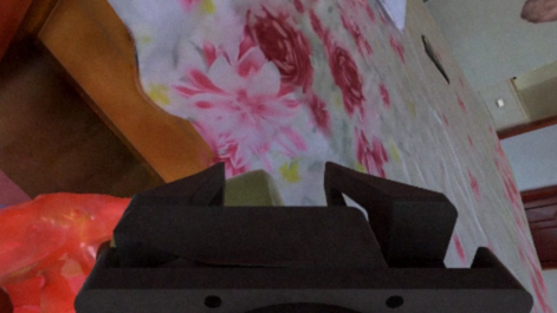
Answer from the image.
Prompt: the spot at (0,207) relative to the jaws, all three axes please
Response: It needs 306 mm left, 147 mm down and 164 mm forward.

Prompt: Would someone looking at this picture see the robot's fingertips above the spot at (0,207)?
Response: Yes.

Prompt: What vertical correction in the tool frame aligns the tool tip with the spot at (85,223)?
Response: 161 mm down in the wrist view.

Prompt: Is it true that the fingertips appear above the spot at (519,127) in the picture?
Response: No.

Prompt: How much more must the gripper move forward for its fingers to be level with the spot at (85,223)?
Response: About 152 mm, forward only.

